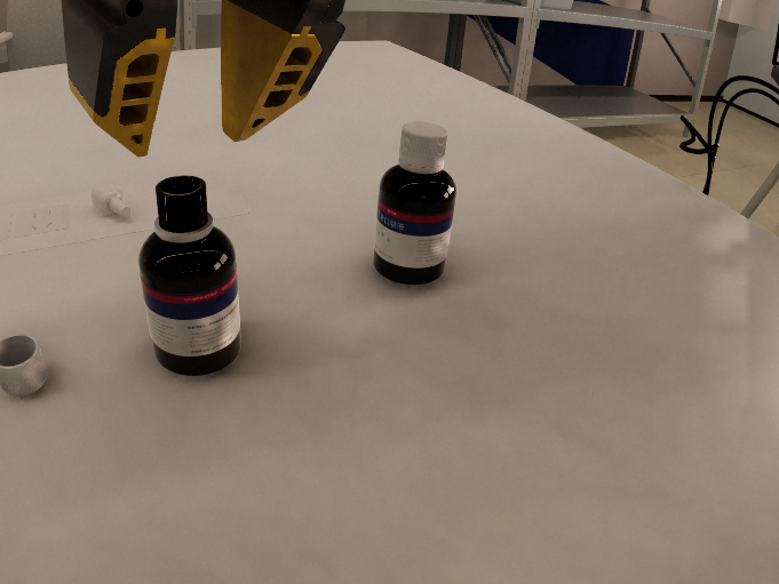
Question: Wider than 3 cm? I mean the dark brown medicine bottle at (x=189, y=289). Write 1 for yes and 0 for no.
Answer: 1

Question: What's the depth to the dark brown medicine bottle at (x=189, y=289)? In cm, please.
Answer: Roughly 25.5 cm.

